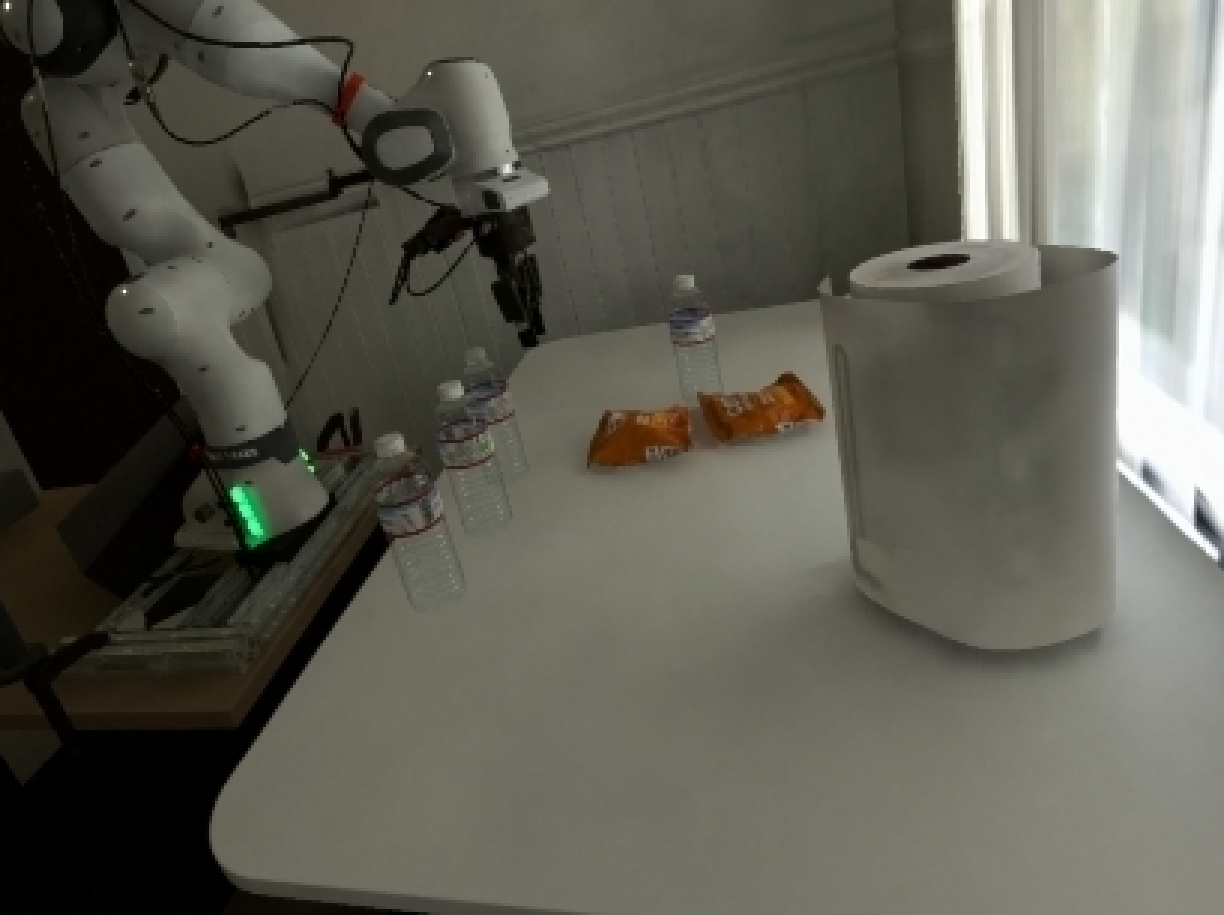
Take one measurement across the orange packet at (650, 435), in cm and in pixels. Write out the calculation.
Real size ≈ 13.9 cm
Opposite edges: (590, 440), (690, 432)
Size in the image = √((690 - 590)² + (440 - 432)²) = 100 px
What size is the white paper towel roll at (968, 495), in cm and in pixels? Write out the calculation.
Real size ≈ 30.5 cm
Opposite edges: (968, 239), (968, 645)
Size in the image = 645 - 239 = 406 px
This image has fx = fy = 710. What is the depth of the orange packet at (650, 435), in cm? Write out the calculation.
Depth = focal length · real size / size in the image = 710 · 13.9 / 100 = 98.7 cm
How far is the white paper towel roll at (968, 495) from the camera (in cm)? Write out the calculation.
Depth = focal length · real size / size in the image = 710 · 30.5 / 406 = 53.3 cm
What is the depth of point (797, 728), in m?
0.518
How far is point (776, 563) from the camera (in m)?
0.695
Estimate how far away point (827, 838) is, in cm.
43.9
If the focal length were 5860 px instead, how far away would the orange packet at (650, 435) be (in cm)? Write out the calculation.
Depth = focal length · real size / size in the image = 5860 · 13.9 / 100 = 814.5 cm
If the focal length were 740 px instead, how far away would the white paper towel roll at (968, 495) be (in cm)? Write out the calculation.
Depth = focal length · real size / size in the image = 740 · 30.5 / 406 = 55.6 cm
